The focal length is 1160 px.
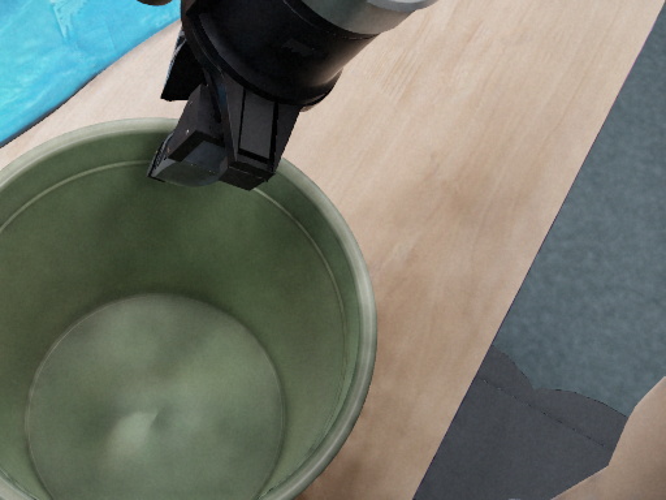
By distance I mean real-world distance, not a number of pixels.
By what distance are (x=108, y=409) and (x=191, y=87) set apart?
0.24 m

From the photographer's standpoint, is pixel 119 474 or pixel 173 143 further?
pixel 119 474

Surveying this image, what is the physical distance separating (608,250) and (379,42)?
2.395 feet

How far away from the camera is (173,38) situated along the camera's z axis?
0.84 m

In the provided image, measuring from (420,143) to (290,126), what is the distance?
341 millimetres

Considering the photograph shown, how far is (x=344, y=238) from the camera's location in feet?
1.92

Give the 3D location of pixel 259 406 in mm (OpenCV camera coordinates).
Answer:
(-47, 101, 747)

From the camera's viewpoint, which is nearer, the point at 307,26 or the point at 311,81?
the point at 307,26

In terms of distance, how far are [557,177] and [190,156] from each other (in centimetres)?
38.9

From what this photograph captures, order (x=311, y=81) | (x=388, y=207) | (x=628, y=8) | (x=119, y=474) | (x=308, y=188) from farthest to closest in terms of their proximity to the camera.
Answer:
1. (x=628, y=8)
2. (x=388, y=207)
3. (x=119, y=474)
4. (x=308, y=188)
5. (x=311, y=81)

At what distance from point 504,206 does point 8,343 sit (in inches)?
14.12

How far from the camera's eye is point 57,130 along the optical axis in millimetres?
802

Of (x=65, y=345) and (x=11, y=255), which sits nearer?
(x=11, y=255)

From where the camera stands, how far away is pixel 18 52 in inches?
32.17

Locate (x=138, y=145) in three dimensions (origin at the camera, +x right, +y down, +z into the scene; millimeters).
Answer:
(-101, -54, 603)

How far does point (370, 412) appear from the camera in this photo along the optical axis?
0.76 metres

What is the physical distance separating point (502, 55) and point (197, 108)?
0.42 m

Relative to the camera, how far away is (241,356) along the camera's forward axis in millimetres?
758

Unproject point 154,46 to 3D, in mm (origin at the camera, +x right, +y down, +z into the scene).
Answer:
(-129, -147, 837)

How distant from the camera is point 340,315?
1.980ft

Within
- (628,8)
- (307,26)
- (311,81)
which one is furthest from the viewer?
(628,8)

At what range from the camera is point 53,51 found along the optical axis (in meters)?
0.82

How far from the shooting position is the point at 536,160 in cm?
84.4
